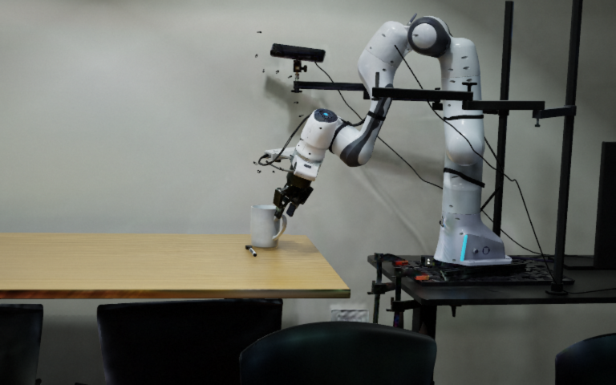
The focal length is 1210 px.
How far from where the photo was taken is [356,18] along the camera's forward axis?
3.944 m

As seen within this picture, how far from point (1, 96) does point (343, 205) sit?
1157mm

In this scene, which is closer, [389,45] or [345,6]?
[389,45]

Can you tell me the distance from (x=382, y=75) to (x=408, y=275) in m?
0.568

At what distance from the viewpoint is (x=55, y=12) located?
3.786m

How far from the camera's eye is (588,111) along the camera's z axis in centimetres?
412.0

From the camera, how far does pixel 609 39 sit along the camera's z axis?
409.6cm

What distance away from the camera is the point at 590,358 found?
2.634 meters

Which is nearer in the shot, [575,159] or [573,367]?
[573,367]

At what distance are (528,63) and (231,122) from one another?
102.0 cm

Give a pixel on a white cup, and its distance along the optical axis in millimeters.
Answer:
(260, 237), 3596 millimeters

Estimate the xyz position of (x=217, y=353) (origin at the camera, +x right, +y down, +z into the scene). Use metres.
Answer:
(-0.218, 0.388, 2.921)

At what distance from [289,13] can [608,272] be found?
1291mm

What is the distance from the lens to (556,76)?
408.3 cm

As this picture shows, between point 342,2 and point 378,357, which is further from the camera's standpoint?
point 342,2

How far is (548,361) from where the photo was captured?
166.22 inches

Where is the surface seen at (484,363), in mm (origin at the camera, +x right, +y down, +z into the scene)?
(609, 592, 4184)

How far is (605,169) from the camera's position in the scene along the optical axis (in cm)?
324.4
